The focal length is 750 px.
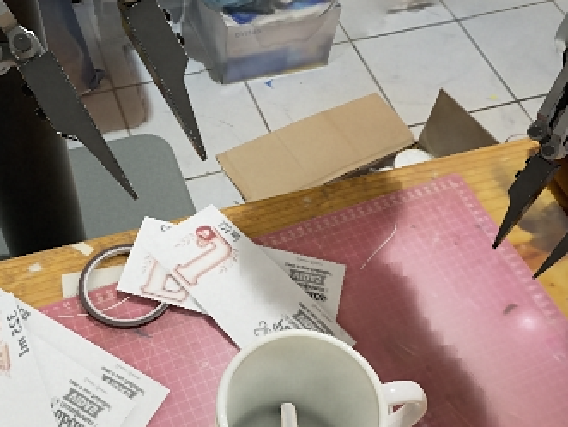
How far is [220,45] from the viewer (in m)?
1.926

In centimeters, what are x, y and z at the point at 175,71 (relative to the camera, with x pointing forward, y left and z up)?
(26.7, 3.9, 5.1)

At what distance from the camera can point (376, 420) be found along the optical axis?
36.3 cm

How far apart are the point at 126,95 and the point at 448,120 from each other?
891 millimetres

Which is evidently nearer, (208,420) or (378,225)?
(208,420)

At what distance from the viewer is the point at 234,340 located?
2.265 feet

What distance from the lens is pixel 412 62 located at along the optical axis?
2138mm

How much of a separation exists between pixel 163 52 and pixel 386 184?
0.587m

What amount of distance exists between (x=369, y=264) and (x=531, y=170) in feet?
1.136

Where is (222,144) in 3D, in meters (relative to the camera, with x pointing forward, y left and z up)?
(1.885, 0.157, 0.173)

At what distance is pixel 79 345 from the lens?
26.50 inches

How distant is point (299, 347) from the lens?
15.27 inches

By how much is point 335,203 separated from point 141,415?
0.308 meters

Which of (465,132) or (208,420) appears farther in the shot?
(465,132)

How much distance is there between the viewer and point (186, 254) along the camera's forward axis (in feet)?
2.412

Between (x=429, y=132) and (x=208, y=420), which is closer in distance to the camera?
(x=208, y=420)

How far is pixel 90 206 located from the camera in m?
1.420
